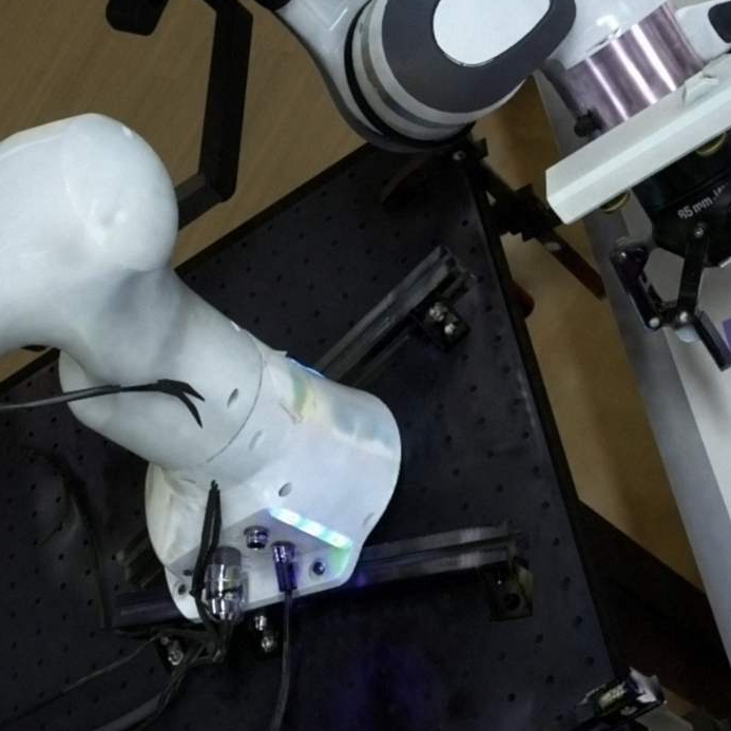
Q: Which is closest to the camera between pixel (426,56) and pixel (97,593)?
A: Pretty sure it's pixel (426,56).
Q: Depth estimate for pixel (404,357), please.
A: It's 1154 millimetres away.
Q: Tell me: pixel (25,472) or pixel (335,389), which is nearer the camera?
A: It looks like pixel (335,389) is nearer.
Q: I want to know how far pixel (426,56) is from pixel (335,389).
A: About 307 millimetres apart.
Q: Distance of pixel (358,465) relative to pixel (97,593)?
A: It comes to 320 millimetres.
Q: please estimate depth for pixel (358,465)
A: Maybe 1037 millimetres.
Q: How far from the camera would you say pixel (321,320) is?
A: Approximately 1229 millimetres.
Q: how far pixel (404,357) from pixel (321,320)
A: Just about 105 millimetres.
